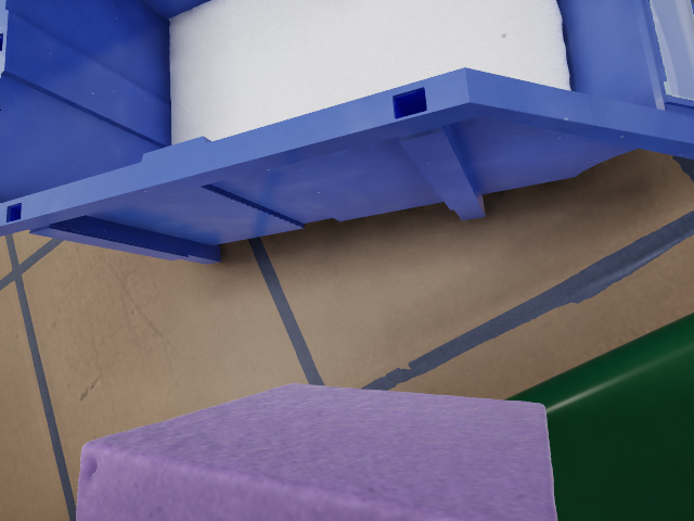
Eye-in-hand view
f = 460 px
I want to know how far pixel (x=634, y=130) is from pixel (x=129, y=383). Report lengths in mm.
362 millimeters
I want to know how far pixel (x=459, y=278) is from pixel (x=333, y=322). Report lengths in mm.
85 millimeters
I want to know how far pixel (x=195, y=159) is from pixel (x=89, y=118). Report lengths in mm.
150 millimeters
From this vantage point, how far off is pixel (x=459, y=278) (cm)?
27 centimeters
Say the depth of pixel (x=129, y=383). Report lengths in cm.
36 centimeters
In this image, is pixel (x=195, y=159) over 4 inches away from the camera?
yes
